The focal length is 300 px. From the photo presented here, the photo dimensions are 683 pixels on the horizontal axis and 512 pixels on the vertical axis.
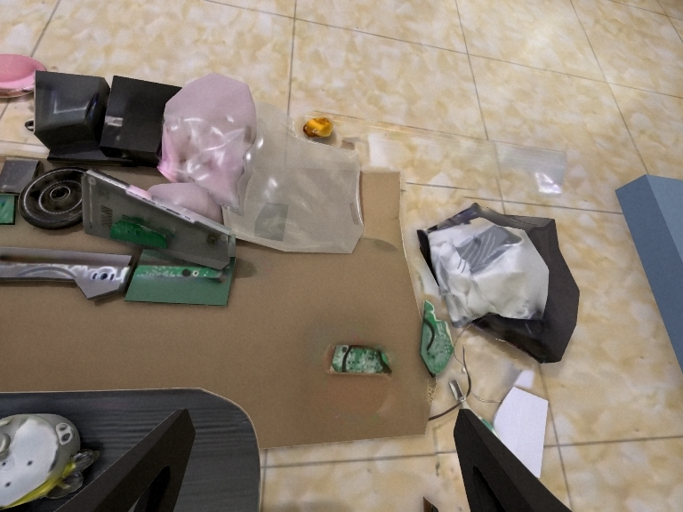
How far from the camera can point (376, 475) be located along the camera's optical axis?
1.444 feet

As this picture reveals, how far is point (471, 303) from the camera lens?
509 mm

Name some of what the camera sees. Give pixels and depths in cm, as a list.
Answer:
- crumpled white sheet [505, 257]: 52.5 cm
- clear plastic bag [285, 200]: 52.5 cm
- black box [121, 124]: 50.8 cm
- grey plastic casing [117, 207]: 44.7 cm
- green circuit board [161, 279]: 46.4 cm

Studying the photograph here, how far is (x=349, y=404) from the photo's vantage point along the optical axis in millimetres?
462

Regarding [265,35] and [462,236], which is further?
[265,35]

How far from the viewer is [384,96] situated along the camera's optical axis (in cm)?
72.0

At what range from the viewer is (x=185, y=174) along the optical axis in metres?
0.499

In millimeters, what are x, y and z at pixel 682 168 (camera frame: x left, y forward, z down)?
(-984, 856, -253)

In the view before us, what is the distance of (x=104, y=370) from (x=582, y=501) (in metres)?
0.766

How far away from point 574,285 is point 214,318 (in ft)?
2.229

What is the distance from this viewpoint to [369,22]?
0.807m

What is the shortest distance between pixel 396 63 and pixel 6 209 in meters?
0.845

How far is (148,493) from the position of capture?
85 mm

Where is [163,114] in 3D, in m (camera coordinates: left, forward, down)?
(0.319, 0.531, -0.254)

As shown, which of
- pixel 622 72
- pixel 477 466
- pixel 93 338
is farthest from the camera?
pixel 622 72

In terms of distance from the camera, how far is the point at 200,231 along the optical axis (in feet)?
1.485

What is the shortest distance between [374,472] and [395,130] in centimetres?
66.6

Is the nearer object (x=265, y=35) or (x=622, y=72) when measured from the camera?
(x=265, y=35)
